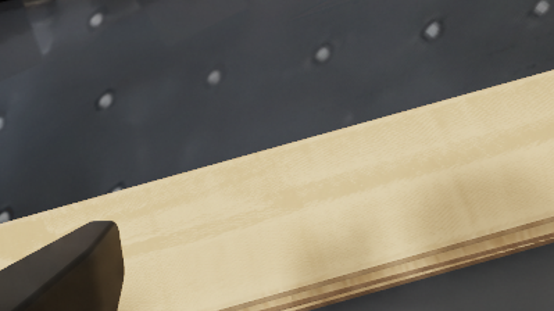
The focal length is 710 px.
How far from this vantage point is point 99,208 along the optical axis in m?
0.44

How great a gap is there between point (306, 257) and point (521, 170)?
13.7 centimetres

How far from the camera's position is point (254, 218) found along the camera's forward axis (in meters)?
0.42

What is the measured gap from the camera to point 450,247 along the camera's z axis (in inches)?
16.16

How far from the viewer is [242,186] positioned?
0.43m

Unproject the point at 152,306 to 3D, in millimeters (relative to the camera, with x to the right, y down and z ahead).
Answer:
(-72, 88, 410)

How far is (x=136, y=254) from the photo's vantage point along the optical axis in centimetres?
42.3

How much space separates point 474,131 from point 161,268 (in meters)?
0.20

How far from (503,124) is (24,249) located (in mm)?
300

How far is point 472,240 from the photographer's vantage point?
40.9 cm

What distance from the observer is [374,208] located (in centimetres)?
41.7

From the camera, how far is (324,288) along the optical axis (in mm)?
418

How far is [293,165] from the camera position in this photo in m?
0.43

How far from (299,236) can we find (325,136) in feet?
0.21

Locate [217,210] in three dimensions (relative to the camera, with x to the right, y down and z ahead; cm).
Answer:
(-3.6, 3.3, 42.8)

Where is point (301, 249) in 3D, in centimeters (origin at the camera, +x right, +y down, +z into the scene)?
(1.5, 5.5, 41.3)

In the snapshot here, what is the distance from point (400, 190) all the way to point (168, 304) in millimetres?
151

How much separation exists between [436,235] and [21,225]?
9.87 inches
